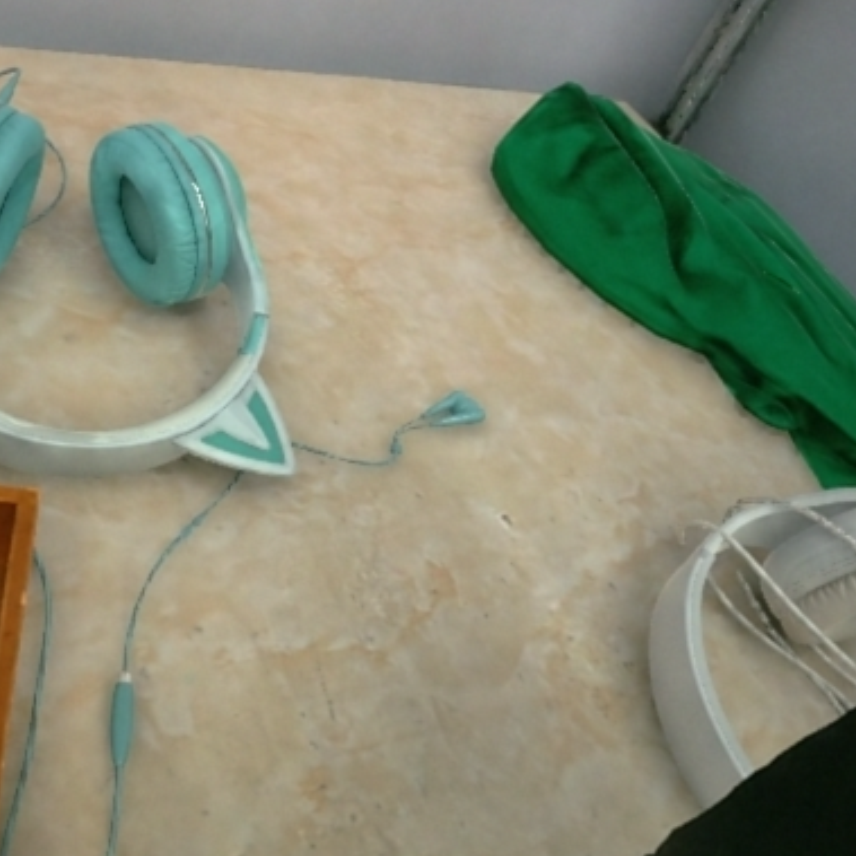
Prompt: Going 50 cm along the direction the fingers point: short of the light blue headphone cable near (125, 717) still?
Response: No.

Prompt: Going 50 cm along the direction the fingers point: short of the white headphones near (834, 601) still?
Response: No.

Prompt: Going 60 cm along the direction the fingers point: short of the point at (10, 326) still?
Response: No.

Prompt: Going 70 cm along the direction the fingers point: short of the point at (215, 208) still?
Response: No.

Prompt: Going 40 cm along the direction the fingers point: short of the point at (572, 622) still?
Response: No.

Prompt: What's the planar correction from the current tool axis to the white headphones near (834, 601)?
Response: Aligning the claw with the white headphones near (834, 601) in gripper coordinates takes 24.0 cm right and 5.4 cm down.

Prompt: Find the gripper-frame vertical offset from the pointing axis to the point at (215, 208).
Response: The TCP, moving up or down in the end effector's frame to center on the point at (215, 208), needs to go 12.0 cm up.

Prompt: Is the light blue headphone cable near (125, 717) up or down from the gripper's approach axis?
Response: To aim directly at the light blue headphone cable near (125, 717), the end effector must shift, in its own frame, down.

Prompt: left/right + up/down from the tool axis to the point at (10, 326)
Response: Shift 12.7 cm left and 6.6 cm up.

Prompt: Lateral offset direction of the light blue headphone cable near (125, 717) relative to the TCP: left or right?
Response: It's left for the light blue headphone cable near (125, 717).

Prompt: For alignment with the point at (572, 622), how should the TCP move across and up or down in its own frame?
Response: Aligning the claw with the point at (572, 622) in the gripper's own frame takes 13.0 cm right and 6.6 cm down.

